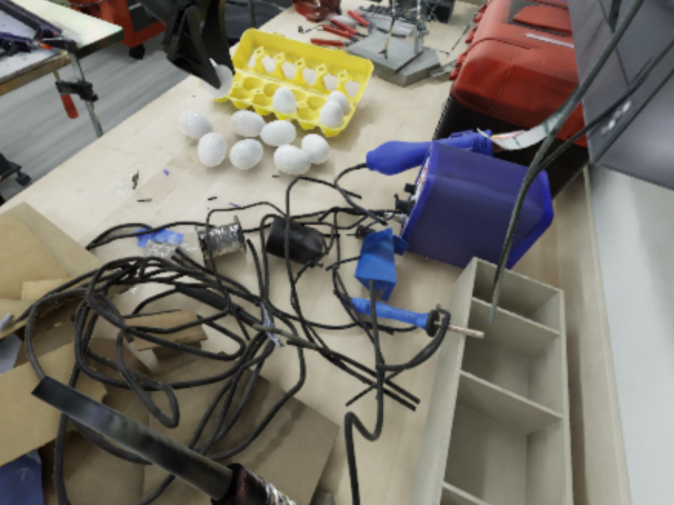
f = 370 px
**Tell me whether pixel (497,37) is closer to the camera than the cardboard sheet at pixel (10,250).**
no

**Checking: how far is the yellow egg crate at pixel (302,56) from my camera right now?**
76.4 centimeters, roughly.

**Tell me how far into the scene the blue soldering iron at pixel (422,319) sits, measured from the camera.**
Approximately 42.2 centimeters.

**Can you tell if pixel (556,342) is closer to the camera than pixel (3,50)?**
yes

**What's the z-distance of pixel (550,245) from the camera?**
The depth is 60.4 centimeters.

